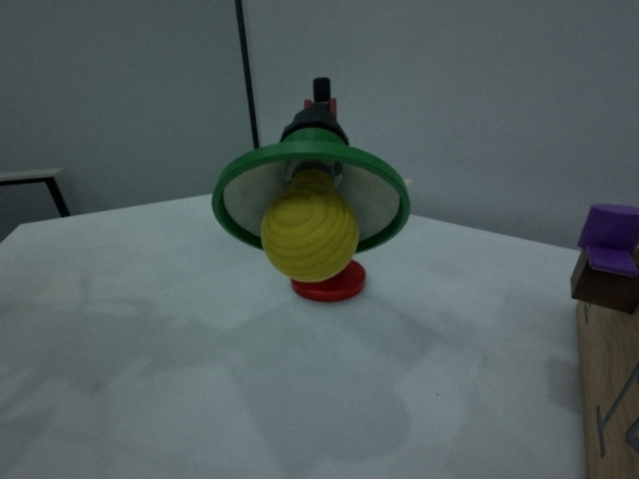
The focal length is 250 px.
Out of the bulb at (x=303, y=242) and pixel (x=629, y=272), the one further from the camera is pixel (x=629, y=272).
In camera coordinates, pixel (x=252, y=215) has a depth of 0.11m.
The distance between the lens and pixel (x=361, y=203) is 0.12m.
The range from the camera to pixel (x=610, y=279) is 0.12m.
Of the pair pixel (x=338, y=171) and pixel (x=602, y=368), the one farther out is pixel (x=602, y=368).
